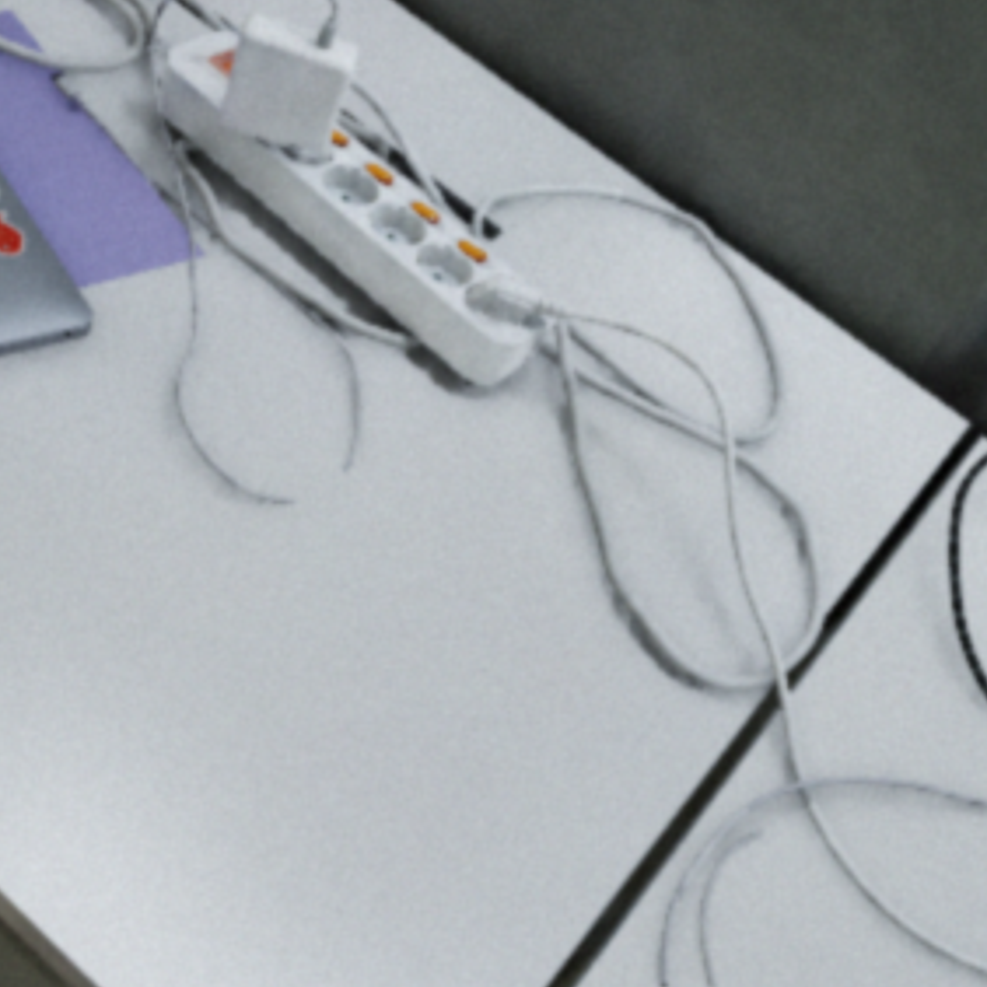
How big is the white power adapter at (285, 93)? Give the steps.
Actual span ≈ 7.4 cm
Edge pixels: (272, 142), (303, 28)
Span in the image = sqrt((303 - 272)^2 + (142 - 28)^2) = 118 px
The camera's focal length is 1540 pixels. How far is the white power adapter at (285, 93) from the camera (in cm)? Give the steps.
Distance = focal length * actual span / span in the image = 1540 * 7.4 / 118 = 96.6 cm
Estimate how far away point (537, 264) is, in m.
1.086
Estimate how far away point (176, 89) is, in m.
1.025
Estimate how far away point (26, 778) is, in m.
0.729
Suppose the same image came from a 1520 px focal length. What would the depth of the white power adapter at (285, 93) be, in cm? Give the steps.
Distance = focal length * actual span / span in the image = 1520 * 7.4 / 118 = 95.3 cm
